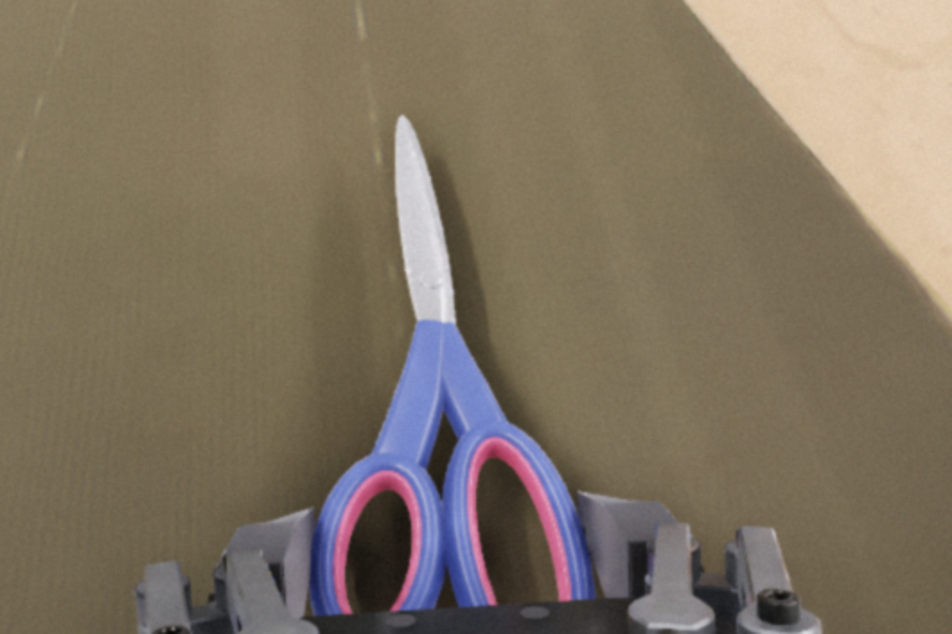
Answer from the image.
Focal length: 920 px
What is point (665, 408)'s position relative to the fingertips, in the tool frame? (in centimeters) Answer in JSON. Positive means left and up and forward. -> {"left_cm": -6.5, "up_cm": 1.8, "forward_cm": 3.1}
What is the blue handled scissors's position relative to the fingertips, in the tool frame? (in centimeters) Answer in JSON. Positive means left and up and forward. -> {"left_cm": 0.1, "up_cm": 3.7, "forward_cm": 1.5}
What is point (27, 20)'s position relative to the fingertips, in the tool frame? (in centimeters) Answer in JSON. Use signs: + is left and up and forward. -> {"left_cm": 15.7, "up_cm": 15.0, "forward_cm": 14.5}
